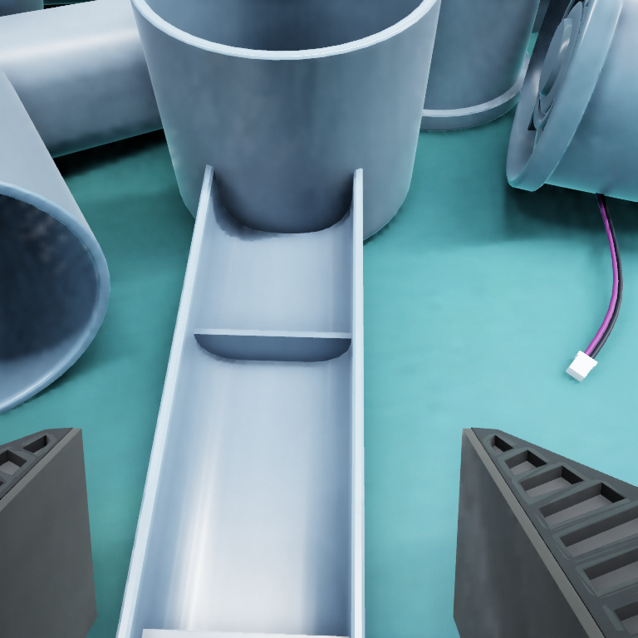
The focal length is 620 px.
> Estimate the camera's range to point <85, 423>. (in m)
approximately 0.124 m
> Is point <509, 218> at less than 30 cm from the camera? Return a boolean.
true
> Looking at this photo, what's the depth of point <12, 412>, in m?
approximately 0.125 m
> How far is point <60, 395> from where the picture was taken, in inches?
approximately 5.0 in
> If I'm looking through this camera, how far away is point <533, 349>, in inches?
approximately 5.3 in
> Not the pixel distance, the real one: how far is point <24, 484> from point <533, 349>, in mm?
approximately 104 mm
